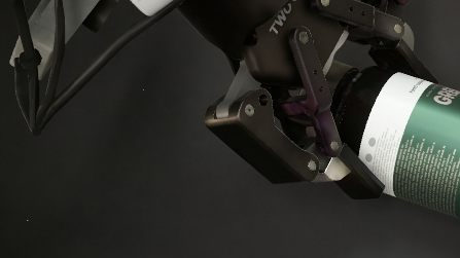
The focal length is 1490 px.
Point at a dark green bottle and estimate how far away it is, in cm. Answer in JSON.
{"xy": [389, 112], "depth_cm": 76.5}
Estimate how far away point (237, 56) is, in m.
0.726
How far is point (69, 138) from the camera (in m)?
0.853
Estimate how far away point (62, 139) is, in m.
0.853
